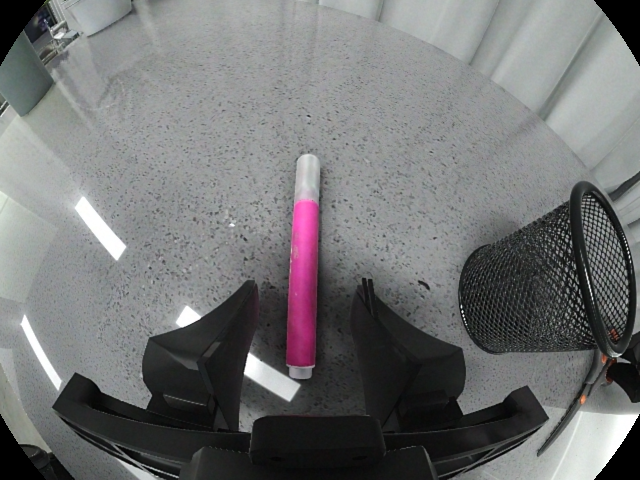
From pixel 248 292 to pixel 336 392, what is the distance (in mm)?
76

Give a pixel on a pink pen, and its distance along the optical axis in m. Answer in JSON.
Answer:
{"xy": [297, 342], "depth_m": 0.117}

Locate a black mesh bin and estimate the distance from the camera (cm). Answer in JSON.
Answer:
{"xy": [490, 283], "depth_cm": 11.8}

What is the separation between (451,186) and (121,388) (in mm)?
279

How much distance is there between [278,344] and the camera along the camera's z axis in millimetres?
129

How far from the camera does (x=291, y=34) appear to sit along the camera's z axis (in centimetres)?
23.8

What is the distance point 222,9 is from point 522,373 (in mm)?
605

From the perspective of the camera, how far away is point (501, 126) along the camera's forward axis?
8.60 inches

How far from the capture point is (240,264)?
142 millimetres

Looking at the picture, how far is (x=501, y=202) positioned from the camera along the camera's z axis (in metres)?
0.178

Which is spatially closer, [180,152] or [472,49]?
[180,152]

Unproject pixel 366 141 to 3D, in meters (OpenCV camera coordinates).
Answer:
(0.036, -0.076, 0.182)

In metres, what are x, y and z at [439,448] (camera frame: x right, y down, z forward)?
(0.025, 0.044, 0.036)

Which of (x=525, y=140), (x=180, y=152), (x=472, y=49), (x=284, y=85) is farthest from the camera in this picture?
(x=472, y=49)

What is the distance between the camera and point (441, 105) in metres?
0.212

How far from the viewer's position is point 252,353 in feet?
0.412

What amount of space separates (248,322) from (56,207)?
22.7cm

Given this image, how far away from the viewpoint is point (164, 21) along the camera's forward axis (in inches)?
10.30

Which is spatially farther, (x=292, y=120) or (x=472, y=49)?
(x=472, y=49)
